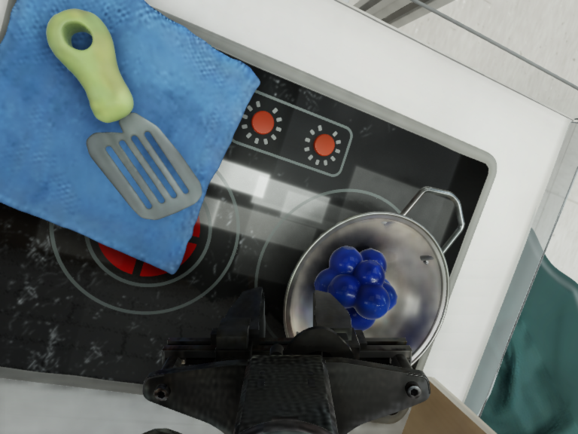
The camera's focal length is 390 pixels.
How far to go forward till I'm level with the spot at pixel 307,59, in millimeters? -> 32 millimeters
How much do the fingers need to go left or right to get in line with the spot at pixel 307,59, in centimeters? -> right 1.1 centimeters
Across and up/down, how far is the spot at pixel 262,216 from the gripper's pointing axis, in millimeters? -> left 14 millimeters, then up 45 millimeters
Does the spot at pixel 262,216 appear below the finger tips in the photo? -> no
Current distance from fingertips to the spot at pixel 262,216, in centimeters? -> 5.2 centimeters
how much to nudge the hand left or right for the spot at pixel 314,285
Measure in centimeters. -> right 1.5 centimeters
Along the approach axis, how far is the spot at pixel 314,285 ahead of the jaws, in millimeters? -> 18 millimeters
